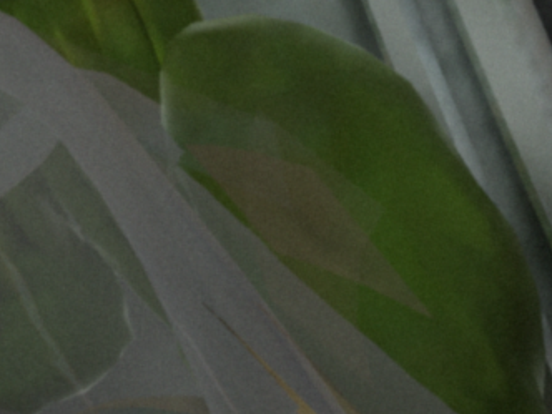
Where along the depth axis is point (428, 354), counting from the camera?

The camera is 27.1 cm from point (428, 354).

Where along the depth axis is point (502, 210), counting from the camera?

The camera is 33.8 cm from point (502, 210).

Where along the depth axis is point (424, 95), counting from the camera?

The camera is 34.4 cm from point (424, 95).

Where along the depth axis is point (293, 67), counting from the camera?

The camera is 29.5 cm from point (293, 67).

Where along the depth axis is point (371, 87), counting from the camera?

The camera is 29.9 cm from point (371, 87).

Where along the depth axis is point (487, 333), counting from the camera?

The camera is 28.0 cm from point (487, 333).

